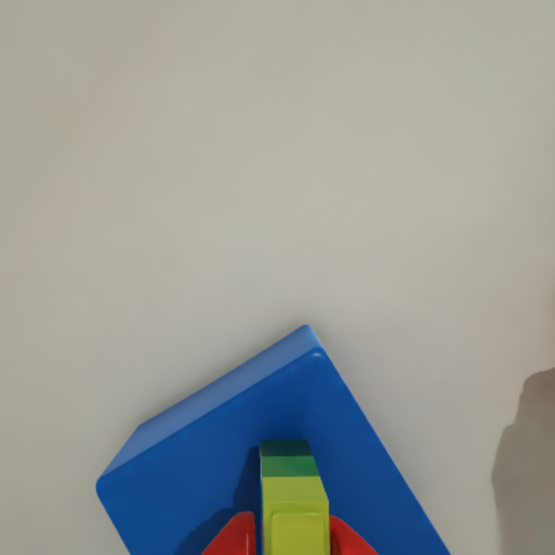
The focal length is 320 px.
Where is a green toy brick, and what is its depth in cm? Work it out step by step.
Pixel: (284, 529)
Edge pixels: (260, 512), (328, 510)
Size in the image = √((328 - 260)² + (512 - 510)²) = 68 px
Real size ≈ 1.6 cm
Distance from the camera = focal length · real size / size in the image = 320 · 1.6 / 68 = 7.5 cm
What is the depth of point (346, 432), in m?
0.120
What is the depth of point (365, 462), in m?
0.120
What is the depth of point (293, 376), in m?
0.122
